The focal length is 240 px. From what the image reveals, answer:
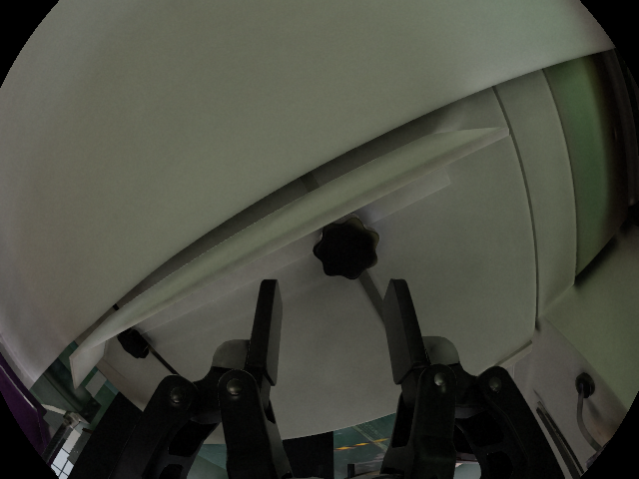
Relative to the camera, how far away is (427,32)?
79 mm

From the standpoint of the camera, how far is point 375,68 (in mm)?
88

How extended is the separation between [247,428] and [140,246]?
121mm

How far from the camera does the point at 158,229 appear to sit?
114 millimetres

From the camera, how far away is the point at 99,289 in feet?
0.43

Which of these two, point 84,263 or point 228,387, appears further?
point 84,263

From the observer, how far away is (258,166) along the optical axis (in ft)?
0.34

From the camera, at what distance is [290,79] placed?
9.1cm

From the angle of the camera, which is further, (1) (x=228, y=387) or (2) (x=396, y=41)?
(2) (x=396, y=41)

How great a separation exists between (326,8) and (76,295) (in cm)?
27.9

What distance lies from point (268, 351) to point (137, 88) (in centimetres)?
14.3

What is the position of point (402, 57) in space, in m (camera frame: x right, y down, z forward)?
(0.038, -0.083, 0.085)

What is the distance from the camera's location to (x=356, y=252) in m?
0.11

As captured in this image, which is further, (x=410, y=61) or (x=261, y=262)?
(x=261, y=262)

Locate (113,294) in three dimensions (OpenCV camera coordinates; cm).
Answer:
(-15.3, 4.1, 13.2)

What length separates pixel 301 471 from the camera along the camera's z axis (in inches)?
16.80

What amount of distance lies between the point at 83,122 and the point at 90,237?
0.08 meters
